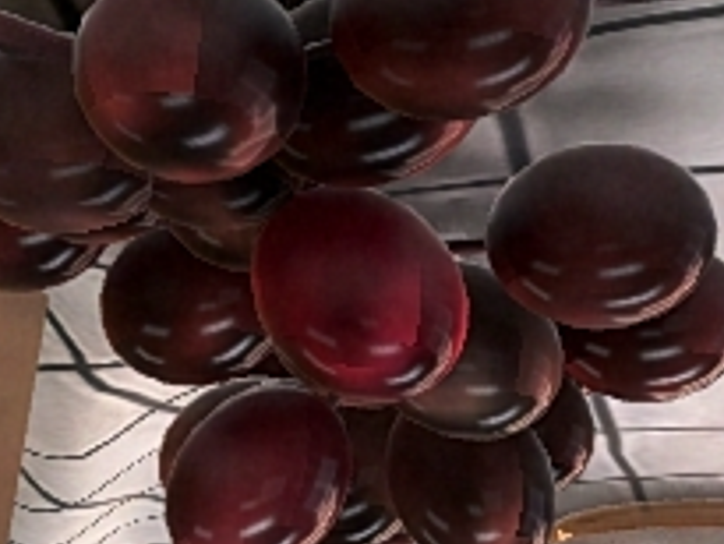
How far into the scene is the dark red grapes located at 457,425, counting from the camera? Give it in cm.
17.1 centimetres.
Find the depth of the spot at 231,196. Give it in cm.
14.7 centimetres.
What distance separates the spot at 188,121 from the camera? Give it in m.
0.129 metres.
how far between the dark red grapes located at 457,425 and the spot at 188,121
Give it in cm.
5.4 centimetres.
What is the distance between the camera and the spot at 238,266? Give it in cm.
16.4 centimetres.
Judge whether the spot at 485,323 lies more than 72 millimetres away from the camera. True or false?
True.
